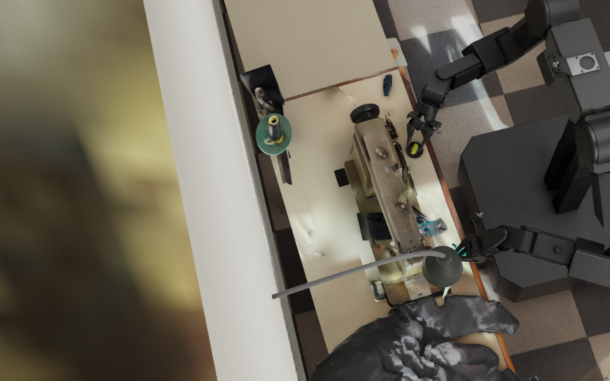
the beige sewing machine at <370, 155> compared to the spot at <555, 130>, nearer: The beige sewing machine at <370, 155>.
distance from camera to the black sewing machine handwheel at <361, 113>: 9.3 ft.
viewer distance to the dark metal bracket at <283, 171>: 9.7 ft.
depth of the spot at <445, 299>: 9.3 ft.
the spot at <463, 252> z-depth: 9.3 ft.
dist the beige sewing machine at <370, 155> to the spot at <555, 130>: 3.7 ft.
the spot at <381, 200> camera depth: 9.0 ft.
